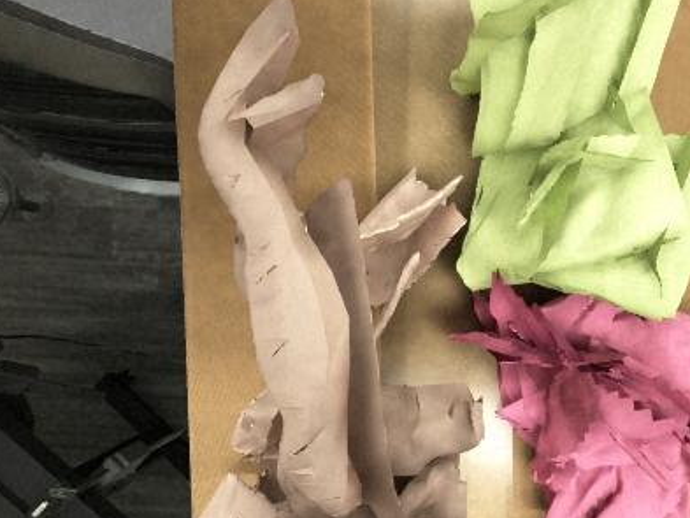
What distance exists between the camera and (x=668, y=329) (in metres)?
0.153

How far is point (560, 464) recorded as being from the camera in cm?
16.2

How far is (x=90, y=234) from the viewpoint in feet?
4.640

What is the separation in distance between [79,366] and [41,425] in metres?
0.244

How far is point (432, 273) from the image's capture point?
223 millimetres

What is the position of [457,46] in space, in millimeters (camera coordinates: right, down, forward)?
(77, -132, 234)

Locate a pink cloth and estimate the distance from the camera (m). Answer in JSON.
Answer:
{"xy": [575, 397], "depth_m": 0.148}

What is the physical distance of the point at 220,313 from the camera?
24.8 centimetres

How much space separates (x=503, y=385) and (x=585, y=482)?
0.069m

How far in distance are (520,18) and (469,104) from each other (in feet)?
0.270

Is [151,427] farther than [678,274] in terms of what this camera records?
Yes

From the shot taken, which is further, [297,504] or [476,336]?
[476,336]

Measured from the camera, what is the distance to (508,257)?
18.1 centimetres

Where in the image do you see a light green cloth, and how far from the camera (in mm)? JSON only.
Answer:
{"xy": [594, 143], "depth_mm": 162}

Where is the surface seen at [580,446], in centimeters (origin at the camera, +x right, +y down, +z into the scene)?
(12.8, 10.2, 15.9)

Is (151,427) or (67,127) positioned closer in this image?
(67,127)

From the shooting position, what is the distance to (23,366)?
1.748 feet

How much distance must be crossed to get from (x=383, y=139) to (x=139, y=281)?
4.366 ft

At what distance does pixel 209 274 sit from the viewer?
0.827ft
